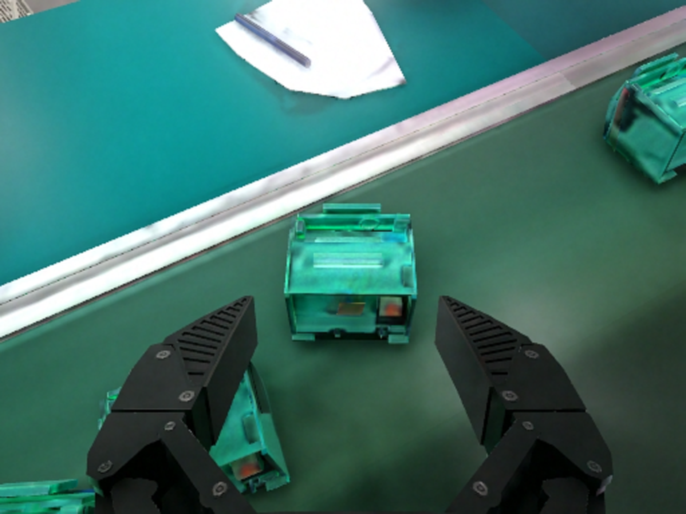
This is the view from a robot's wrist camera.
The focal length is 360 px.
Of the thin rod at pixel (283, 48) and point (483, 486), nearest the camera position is point (483, 486).
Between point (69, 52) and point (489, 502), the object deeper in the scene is point (69, 52).
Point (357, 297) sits 0.21 m from the camera.
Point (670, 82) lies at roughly 0.27 m from the camera.
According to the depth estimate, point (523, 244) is 0.26 m from the camera.
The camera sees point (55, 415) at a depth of 0.22 m.
